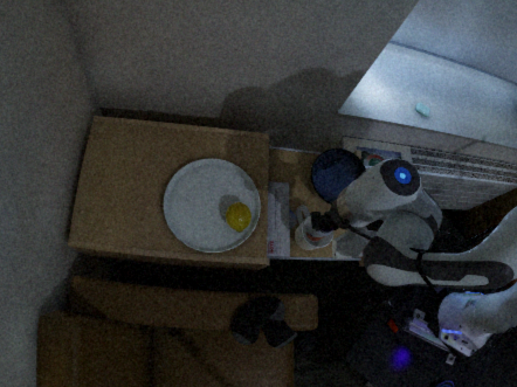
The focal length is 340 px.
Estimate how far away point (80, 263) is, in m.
0.905
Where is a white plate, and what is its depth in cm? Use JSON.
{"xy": [191, 212], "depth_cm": 87.5}
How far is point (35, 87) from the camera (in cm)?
55.7
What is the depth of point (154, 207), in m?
0.857
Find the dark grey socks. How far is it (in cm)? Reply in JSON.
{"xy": [255, 312], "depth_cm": 83.1}
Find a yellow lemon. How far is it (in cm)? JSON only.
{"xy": [242, 221], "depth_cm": 85.2}
